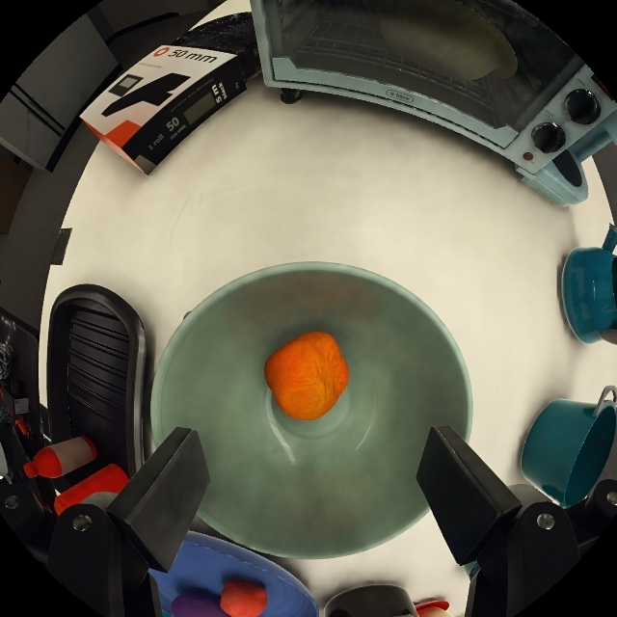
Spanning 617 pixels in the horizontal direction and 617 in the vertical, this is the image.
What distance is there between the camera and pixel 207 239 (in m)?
0.207

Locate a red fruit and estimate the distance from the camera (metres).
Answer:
[235, 588], 0.142 metres

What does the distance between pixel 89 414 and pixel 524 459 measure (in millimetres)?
476

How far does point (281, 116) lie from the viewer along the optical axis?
22.1cm

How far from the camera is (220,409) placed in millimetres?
156

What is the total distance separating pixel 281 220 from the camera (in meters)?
0.208

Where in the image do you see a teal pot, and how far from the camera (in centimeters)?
[557, 436], 13.9 centimeters

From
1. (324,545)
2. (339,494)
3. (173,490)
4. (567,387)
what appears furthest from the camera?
(567,387)

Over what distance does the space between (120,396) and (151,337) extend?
0.072 metres

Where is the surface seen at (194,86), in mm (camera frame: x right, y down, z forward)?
(-115, -223, 169)

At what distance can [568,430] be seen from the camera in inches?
5.14

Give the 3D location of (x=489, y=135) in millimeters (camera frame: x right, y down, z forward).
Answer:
(182, -174, 169)

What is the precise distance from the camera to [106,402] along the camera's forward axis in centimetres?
18.7

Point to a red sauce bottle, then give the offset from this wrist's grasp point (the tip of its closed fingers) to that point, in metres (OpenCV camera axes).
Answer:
(76, 458), offset (-0.237, 0.107, 0.079)

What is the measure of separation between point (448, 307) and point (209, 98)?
1.063 ft

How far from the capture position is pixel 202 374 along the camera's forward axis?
0.455 feet

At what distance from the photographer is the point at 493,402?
190 mm

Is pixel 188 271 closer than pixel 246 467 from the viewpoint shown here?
No

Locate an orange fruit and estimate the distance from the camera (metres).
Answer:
(308, 362), 0.138 metres

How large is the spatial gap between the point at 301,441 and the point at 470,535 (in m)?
0.161

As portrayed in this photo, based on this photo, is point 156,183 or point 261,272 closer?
point 261,272
